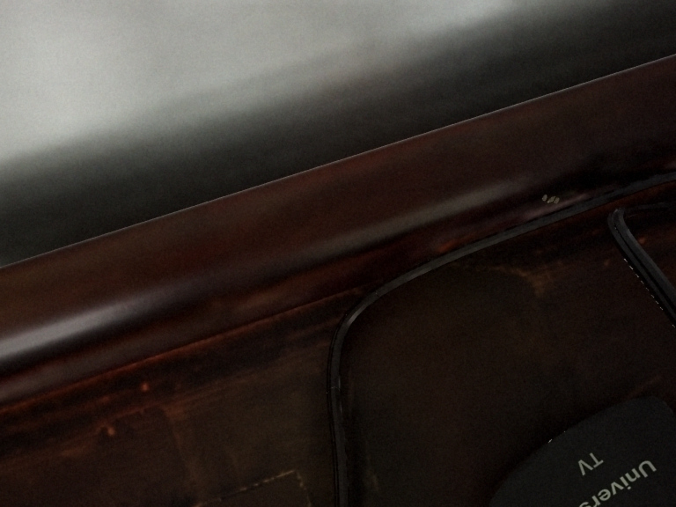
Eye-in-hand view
### Check: the black cord at [421, 268] nearer than 30 cm to camera?
yes

### Need the farther of the surface at [3, 392] and the surface at [29, 237] from the camera.
the surface at [29, 237]

### At what distance from the camera does the surface at [18, 242] appear?
26.6 cm

### Please identify which of the surface at [47, 195] and the surface at [209, 320] is nearest the camera.
the surface at [209, 320]

### How long would a straight line from the black cord at [421, 268] to the surface at [3, 392] be?
10.6 cm

